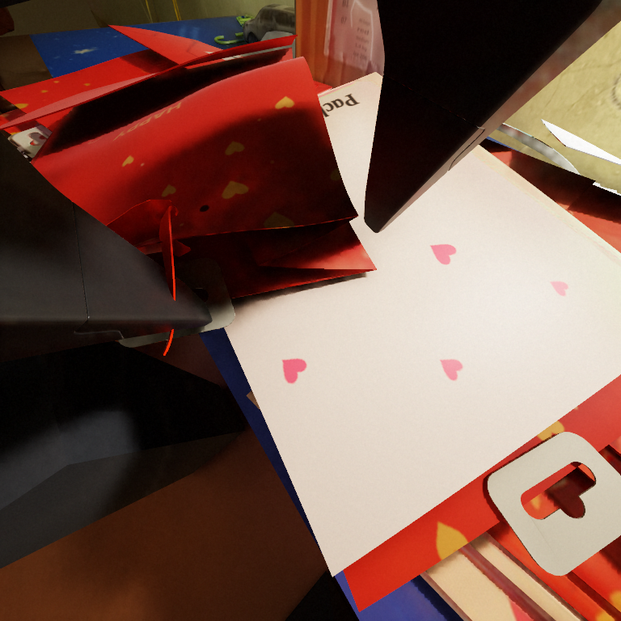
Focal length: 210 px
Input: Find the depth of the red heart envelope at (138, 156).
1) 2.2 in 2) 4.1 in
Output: 2) 4.1 in
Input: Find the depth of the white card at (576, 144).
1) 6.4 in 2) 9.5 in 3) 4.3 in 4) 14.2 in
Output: 1) 6.4 in
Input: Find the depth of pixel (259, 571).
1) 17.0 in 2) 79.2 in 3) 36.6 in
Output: 1) 17.0 in
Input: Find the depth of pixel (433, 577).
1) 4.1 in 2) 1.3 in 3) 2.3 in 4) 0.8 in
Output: 1) 4.1 in
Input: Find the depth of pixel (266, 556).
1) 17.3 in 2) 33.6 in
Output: 1) 17.3 in
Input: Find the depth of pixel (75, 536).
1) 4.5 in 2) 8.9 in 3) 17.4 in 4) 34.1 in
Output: 3) 17.4 in
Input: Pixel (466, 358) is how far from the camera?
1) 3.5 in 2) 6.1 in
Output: 1) 3.5 in
